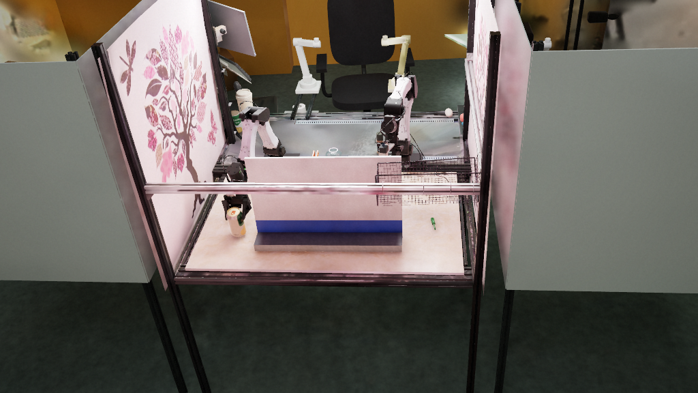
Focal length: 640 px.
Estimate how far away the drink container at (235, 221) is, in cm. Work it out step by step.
Actual size ≈ 12.8 cm
Edges: (232, 207), (240, 236)
Size in pixels = √((240 − 232)² + (236 − 207)²) = 30 px
Distance = focal length × actual size ÷ size in pixels = 640 × 12.8 ÷ 30 = 273.1 cm
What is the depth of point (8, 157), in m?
2.235
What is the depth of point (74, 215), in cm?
236.5
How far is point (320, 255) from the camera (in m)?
2.544
